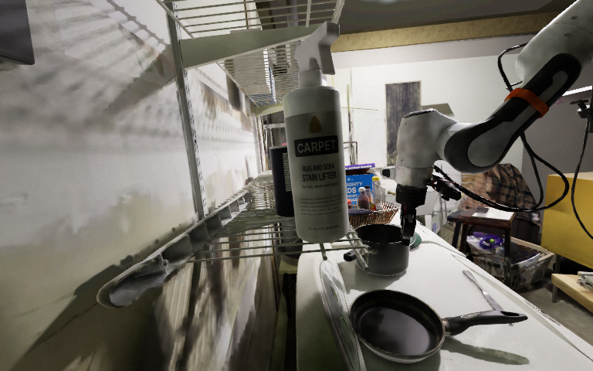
Prompt: Estimate the distance from the camera to the long ribbed bar at (152, 274).
Response: Approx. 0.262 m

Prompt: Say the depth of the large white bottle at (310, 175).
Response: Approx. 0.300 m

Prompt: From the camera's point of view, is the black pan at (402, 314) more than 0.3 m away? (yes/no)
Response: Yes

Prompt: what is distance of the stool at (465, 220) to the camera
Response: Approx. 1.806 m

Prompt: Find the real distance, not the image one, between the black pan at (402, 314) and the large white bottle at (310, 175).
Response: Approx. 0.509 m

